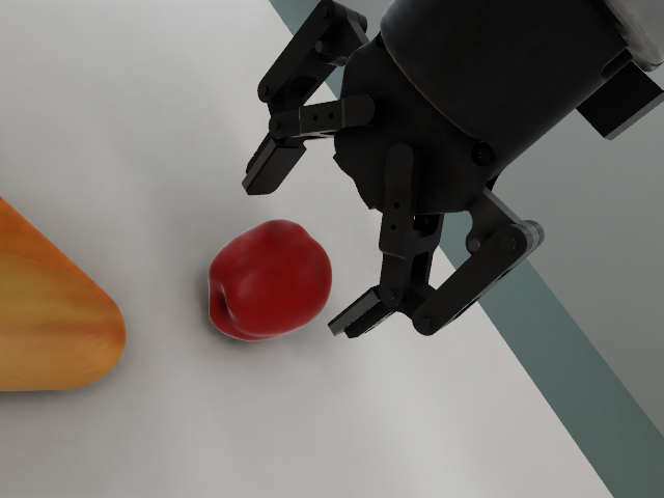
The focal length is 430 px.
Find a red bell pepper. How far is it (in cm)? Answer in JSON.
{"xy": [265, 292], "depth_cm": 21.1}
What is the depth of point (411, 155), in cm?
16.0
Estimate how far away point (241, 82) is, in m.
0.421
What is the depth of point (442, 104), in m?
0.136
